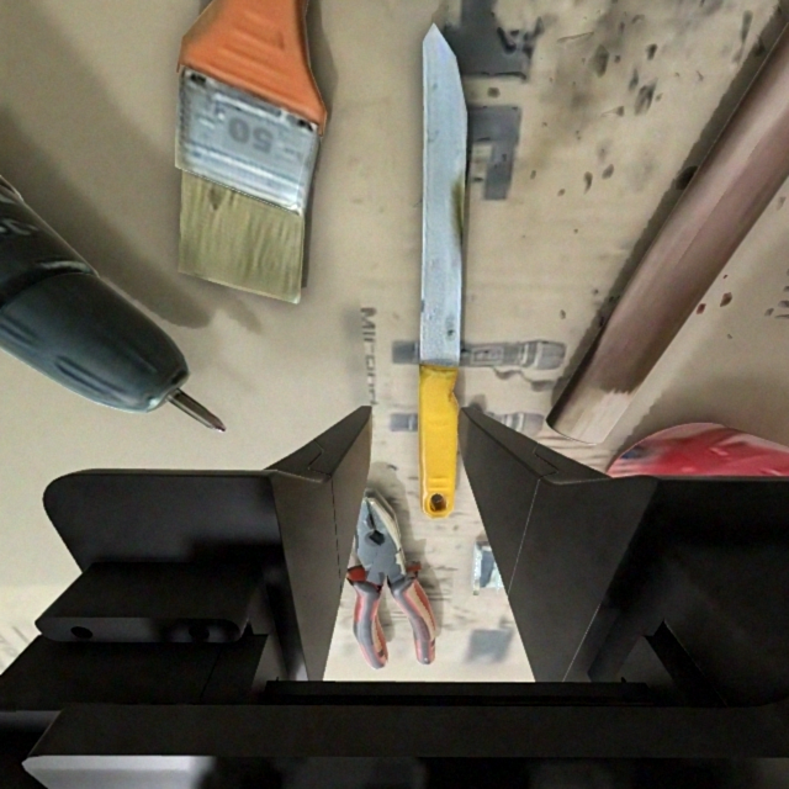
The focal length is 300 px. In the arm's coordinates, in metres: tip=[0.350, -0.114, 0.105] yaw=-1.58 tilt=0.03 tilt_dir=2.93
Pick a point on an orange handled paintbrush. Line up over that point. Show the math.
Orange handled paintbrush: at (227, 51)
Going straight down, the gripper lands at: (408, 360)
Error right in the image ≈ -0.069 m
Error up in the image ≈ 0.118 m
Image right, in the arm's axes = (cos(yaw), sin(yaw)) = (cos(-1.58), sin(-1.58)) = (-0.009, -1.000)
Image up, in the arm's axes = (-sin(yaw), cos(yaw)) = (1.000, -0.009)
Move = error right × image right + error up × image up = -0.069 × (-0.009, -1.000) + 0.118 × (1.000, -0.009) = (0.119, 0.068) m
Target = tip + move = (0.350, -0.114) + (0.119, 0.068) = (0.469, -0.046) m
Length of the move = √(0.119² + 0.068²) = 0.137 m
Already lined up (within 0.02 m)? 0.137 ≥ 0.02, so no
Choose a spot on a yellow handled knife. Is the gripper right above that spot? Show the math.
Yellow handled knife: at (449, 121)
Going straight down, the gripper lands at: (408, 360)
Error right in the image ≈ 0.012 m
Error up in the image ≈ 0.102 m
Image right, in the arm's axes = (cos(yaw), sin(yaw)) = (cos(-1.58), sin(-1.58)) = (-0.009, -1.000)
Image up, in the arm's axes = (-sin(yaw), cos(yaw)) = (1.000, -0.009)
Move = error right × image right + error up × image up = 0.012 × (-0.009, -1.000) + 0.102 × (1.000, -0.009) = (0.102, -0.013) m
Target = tip + move = (0.350, -0.114) + (0.102, -0.013) = (0.452, -0.127) m
Length of the move = √(0.102² + (-0.013)²) = 0.103 m
Lined up (within 0.02 m)? 0.103 ≥ 0.02, so no
